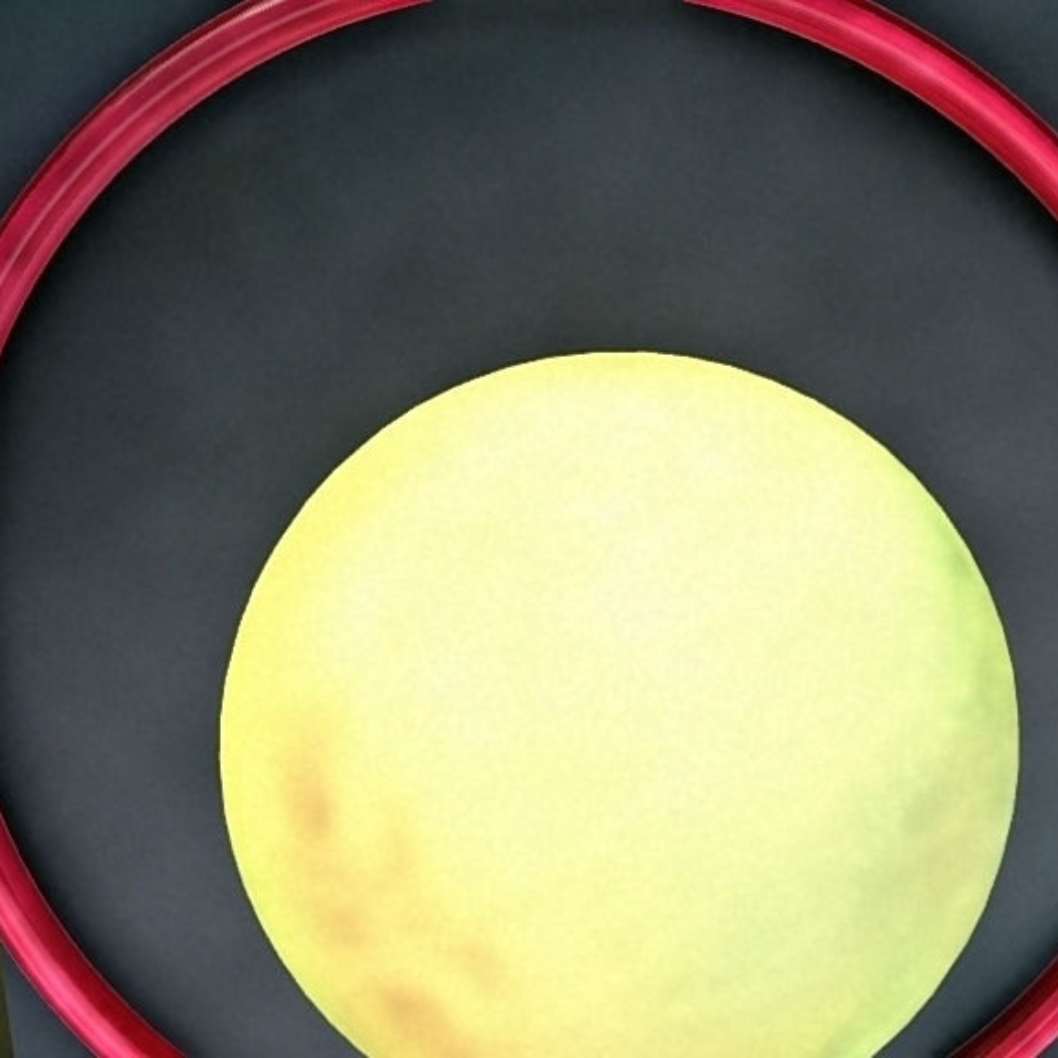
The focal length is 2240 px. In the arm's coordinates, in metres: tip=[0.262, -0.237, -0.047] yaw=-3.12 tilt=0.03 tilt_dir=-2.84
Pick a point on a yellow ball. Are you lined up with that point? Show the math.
Yellow ball: pixel (605, 585)
Where the gripper would land: (665, 905)
Offset right in the image ≈ -0.003 m
Offset up in the image ≈ 0.022 m
Image right, in the arm's axes = (cos(yaw), sin(yaw)) = (cos(-3.12), sin(-3.12)) = (-1.000, -0.022)
Image up, in the arm's axes = (-sin(yaw), cos(yaw)) = (0.022, -1.000)
Move = offset right × image right + offset up × image up = -0.003 × (-1.000, -0.022) + 0.022 × (0.022, -1.000) = (0.003, -0.022) m
Goal = tip + move = (0.262, -0.237) + (0.003, -0.022) = (0.265, -0.259) m
Length of the move = √(0.003² + (-0.022)²) = 0.022 m
Lined up (within 0.02 m)? 0.022 ≥ 0.02, so no
